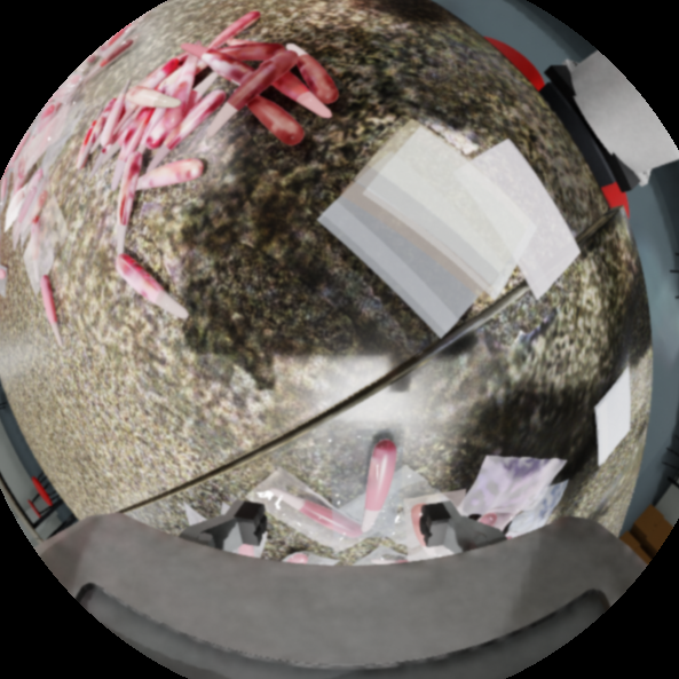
Checking the filled bag located at (365, 454) against the plastic bag located at (410, 175), the farther from the camera turns out to be the filled bag.
Ranking point (474, 449) and point (267, 174) by depth, the farther comes out as point (474, 449).
Comparing point (230, 432) with point (399, 125), the object at greater depth is point (230, 432).
